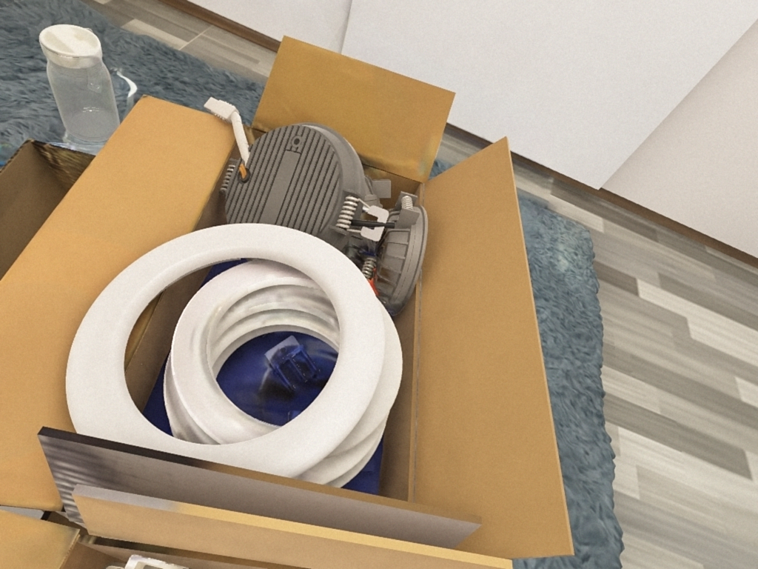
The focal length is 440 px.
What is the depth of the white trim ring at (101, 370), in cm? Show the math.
True span ≈ 14.7 cm
Edges: (88, 310), (381, 372)
Span in pixels = √((381 − 88)² + (372 − 310)²) = 299 px
Depth = focal length × true span / span in pixels = 440 × 14.7 / 299 = 21.6 cm
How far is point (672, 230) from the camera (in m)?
1.20
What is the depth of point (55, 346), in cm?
21.3
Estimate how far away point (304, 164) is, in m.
0.28
